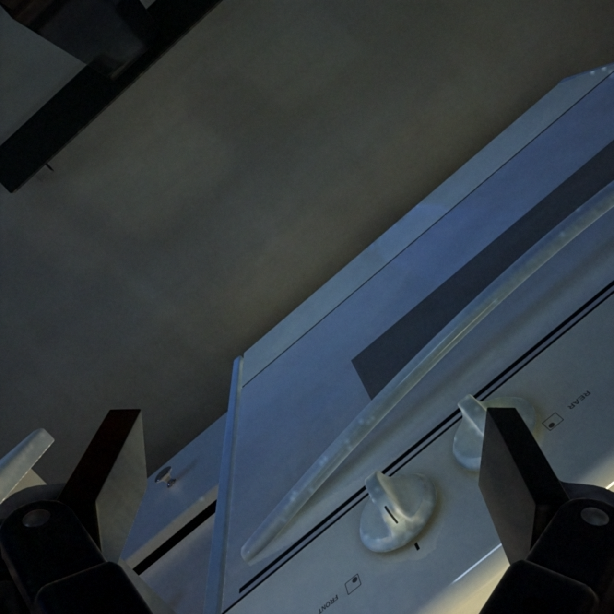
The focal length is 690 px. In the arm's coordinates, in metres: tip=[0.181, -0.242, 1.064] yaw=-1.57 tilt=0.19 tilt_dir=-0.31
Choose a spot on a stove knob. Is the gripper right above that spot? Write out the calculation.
Stove knob: pixel (412, 508)
Spot straight below the gripper: (272, 222)
Offset right in the picture: about 0.072 m
Offset up in the picture: about -0.123 m
Picture right, in the arm's axes = (cos(yaw), sin(yaw)) = (cos(-1.57), sin(-1.57)) = (0.001, -1.000)
Picture up, in the arm's axes = (-sin(yaw), cos(yaw)) = (1.000, 0.001)
Move = offset right * picture right + offset up * picture up = 0.072 * (0.001, -1.000) + (-0.123) * (1.000, 0.001) = (-0.123, -0.072) m
Goal = tip + move = (0.181, -0.242) + (-0.123, -0.072) = (0.058, -0.314) m
Distance to move = sqrt((-0.123)^2 + (-0.072)^2) = 0.143 m
Lined up (within 0.02 m)? 0.143 >= 0.02, so no
